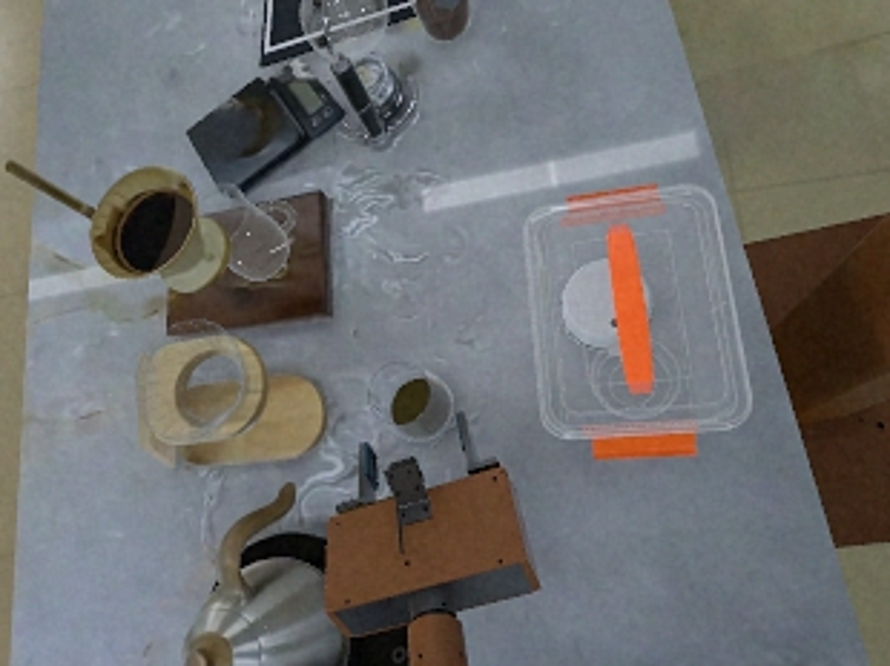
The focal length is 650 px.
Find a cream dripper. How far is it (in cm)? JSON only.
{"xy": [185, 277], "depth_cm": 65.6}
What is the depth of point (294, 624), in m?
0.571
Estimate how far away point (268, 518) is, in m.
0.603
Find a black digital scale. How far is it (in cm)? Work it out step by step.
Pixel: (282, 107)
Edges: (206, 171), (321, 83)
Apparent size = sqrt((321 - 206)**2 + (171 - 83)**2) = 145 px
Actual size ~ 19.0 cm
Depth = focal length * actual size / apparent size = 650 * 19.0 / 145 = 85.2 cm
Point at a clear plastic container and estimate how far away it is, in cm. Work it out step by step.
Pixel: (661, 294)
Edges: (625, 192), (648, 436)
Apparent size = sqrt((648 - 625)**2 + (436 - 192)**2) = 245 px
Actual size ~ 21.1 cm
Depth = focal length * actual size / apparent size = 650 * 21.1 / 245 = 56.0 cm
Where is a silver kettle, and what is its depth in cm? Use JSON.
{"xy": [291, 612], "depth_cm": 57.7}
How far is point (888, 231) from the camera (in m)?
0.631
